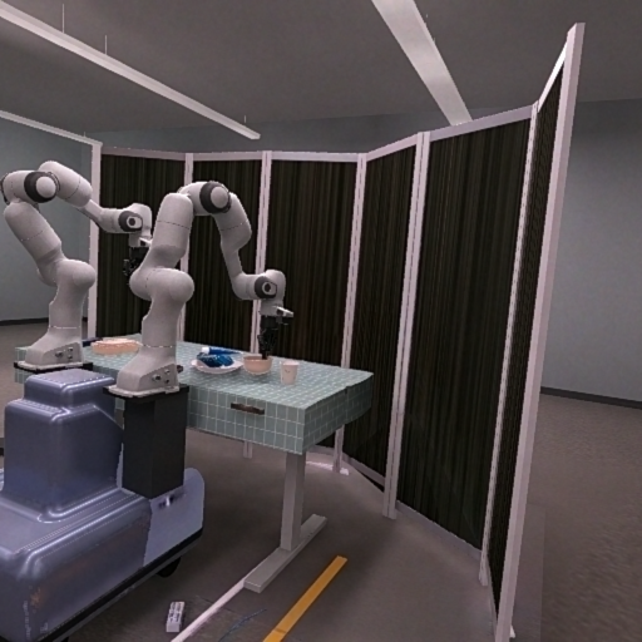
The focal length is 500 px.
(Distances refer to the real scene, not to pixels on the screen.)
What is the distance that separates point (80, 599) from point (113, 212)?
1.377 meters

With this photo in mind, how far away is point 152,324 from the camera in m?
1.569

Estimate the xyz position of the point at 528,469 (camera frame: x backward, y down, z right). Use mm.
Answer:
(-1315, 392, 547)

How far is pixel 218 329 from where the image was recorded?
302.0 centimetres

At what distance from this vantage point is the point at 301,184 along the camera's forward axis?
2784 mm

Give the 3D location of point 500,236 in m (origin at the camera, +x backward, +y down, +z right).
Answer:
(-1.882, -0.319, 0.679)

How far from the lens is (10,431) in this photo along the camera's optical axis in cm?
154.0

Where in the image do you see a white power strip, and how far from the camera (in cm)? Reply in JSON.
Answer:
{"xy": [178, 612], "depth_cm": 160.1}

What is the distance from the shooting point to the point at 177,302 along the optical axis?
154.3 centimetres

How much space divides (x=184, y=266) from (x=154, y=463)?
172.0 cm

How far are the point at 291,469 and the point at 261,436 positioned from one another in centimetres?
39.5

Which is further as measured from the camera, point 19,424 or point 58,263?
point 58,263

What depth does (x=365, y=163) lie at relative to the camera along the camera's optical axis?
8.792ft

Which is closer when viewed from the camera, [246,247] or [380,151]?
[380,151]

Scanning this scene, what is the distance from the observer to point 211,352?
230.7 centimetres

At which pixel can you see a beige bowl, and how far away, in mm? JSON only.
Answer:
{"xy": [255, 366], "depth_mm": 1856}

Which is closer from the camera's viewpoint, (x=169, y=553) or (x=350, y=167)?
(x=169, y=553)

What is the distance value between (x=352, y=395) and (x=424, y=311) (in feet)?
1.787

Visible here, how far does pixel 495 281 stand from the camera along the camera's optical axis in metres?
1.900
